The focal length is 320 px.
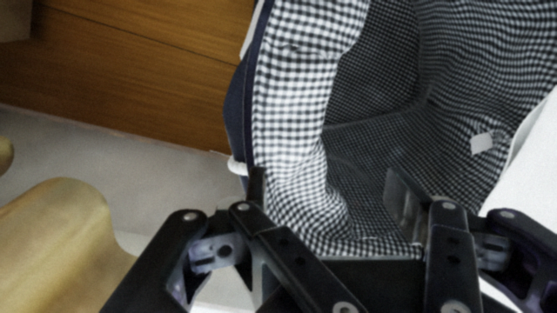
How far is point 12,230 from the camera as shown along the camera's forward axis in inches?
12.91

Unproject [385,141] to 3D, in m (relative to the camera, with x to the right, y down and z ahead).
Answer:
(0.191, -0.027, 0.571)

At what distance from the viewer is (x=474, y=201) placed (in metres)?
0.374

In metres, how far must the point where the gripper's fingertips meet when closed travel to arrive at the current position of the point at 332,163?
0.338

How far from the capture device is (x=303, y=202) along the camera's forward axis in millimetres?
327

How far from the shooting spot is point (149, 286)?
81 mm

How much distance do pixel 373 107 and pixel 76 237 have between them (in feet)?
1.876

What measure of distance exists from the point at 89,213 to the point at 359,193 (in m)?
0.351

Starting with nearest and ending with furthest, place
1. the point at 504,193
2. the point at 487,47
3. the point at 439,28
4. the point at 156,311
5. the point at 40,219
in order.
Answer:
the point at 156,311
the point at 504,193
the point at 40,219
the point at 487,47
the point at 439,28

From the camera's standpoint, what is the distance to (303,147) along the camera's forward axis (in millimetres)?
267

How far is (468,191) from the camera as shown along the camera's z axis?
0.397m

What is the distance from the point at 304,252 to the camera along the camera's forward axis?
0.088 m

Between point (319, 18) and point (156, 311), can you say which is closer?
point (156, 311)

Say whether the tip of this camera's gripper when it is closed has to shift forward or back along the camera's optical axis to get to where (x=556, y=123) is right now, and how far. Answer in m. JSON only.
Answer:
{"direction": "forward", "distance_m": 0.058}

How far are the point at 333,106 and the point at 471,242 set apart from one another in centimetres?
60.1

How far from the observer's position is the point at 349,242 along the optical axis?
339mm

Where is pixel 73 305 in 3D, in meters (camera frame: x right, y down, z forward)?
(-0.239, 0.174, 0.372)

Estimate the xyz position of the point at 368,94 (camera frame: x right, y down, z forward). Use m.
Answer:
(0.188, -0.130, 0.668)

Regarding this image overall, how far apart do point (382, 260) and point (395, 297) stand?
15mm

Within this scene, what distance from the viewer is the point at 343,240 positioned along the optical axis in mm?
341

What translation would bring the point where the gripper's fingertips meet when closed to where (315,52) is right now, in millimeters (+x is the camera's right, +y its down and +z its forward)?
(4, -90, 69)

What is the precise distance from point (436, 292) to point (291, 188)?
0.772 ft

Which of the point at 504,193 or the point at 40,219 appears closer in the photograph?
the point at 504,193

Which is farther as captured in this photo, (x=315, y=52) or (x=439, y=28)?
(x=439, y=28)

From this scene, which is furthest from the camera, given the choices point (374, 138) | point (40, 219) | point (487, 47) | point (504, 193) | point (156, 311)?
point (374, 138)

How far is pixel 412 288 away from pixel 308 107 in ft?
0.612

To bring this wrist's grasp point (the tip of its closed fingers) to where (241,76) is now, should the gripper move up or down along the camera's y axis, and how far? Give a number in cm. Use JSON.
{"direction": "up", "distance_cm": 9.1}
